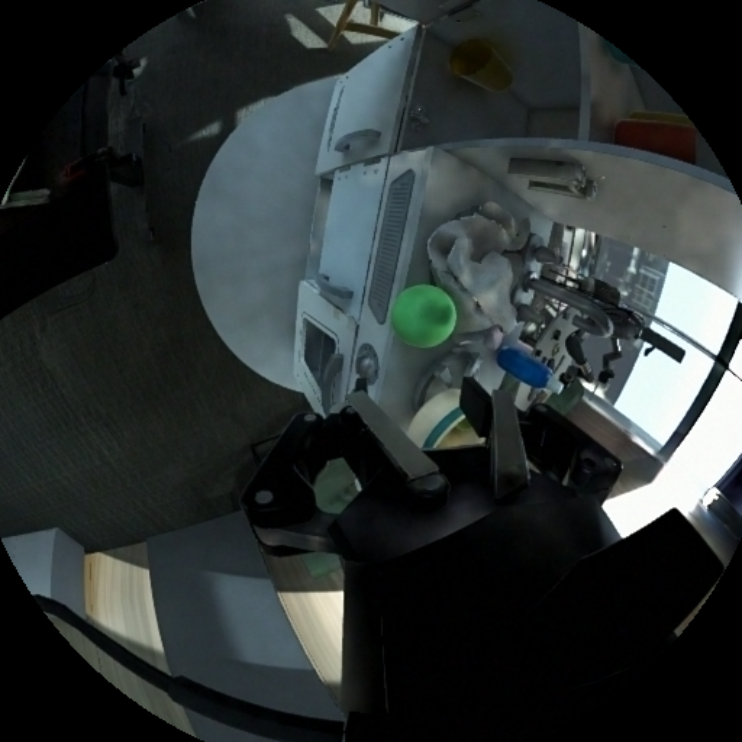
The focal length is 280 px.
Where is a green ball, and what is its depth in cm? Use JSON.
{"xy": [419, 315], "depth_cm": 25.4}
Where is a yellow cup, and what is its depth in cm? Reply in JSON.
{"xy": [483, 74], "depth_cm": 20.6}
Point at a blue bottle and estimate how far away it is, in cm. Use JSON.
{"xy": [520, 368], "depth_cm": 41.9}
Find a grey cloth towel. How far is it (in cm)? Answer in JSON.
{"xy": [480, 238], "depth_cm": 30.4}
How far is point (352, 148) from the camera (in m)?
0.354
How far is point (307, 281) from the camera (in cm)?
59.8
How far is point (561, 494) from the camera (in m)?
0.071
